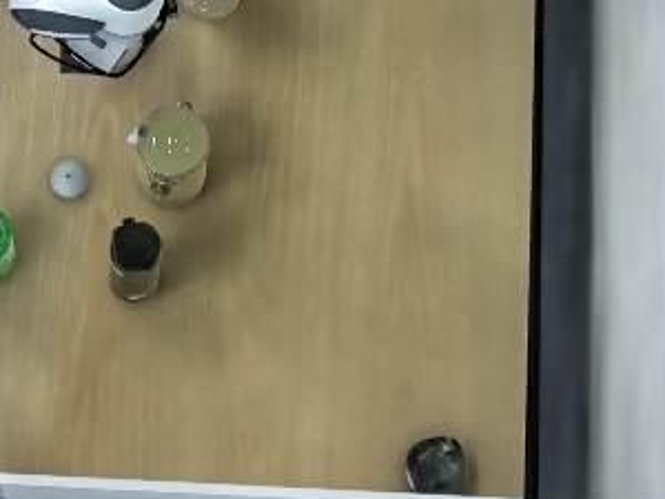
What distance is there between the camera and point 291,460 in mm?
3768

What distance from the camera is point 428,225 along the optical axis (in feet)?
12.626

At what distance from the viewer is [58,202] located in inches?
150.45

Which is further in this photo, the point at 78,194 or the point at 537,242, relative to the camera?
the point at 537,242

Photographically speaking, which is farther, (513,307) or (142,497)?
(513,307)

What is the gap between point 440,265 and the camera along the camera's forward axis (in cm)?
383.8

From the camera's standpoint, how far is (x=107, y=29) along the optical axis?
3450 mm

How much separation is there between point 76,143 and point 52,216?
4.08 inches

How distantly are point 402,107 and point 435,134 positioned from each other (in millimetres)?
57

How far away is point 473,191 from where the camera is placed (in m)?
3.862

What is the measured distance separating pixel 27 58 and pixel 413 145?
52.3 cm

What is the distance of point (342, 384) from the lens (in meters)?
3.794

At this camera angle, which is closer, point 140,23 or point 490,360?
point 140,23

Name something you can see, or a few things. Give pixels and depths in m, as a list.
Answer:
- black thermos bottle (118, 282): 3.701 m
- olive green canister (176, 136): 3.677 m

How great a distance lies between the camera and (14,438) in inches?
147.65

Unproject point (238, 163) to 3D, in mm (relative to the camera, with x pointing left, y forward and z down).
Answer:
(124, 3849, -114)

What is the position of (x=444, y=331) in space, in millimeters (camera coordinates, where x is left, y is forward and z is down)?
(-146, 3819, 107)

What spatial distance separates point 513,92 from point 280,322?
0.443 m
